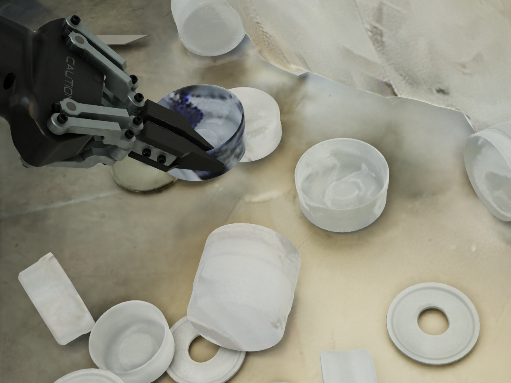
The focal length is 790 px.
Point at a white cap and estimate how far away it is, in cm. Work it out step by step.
Location: (335, 202)
Endpoints: (341, 138), (341, 232)
Apparent size = 232 - 138 = 94 px
Actual size ≈ 6.6 cm
Distance from the camera = focal length × actual size / apparent size = 790 × 6.6 / 94 = 55.5 cm
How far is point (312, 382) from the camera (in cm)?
46.1
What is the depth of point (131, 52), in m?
0.662
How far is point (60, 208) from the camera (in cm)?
56.5
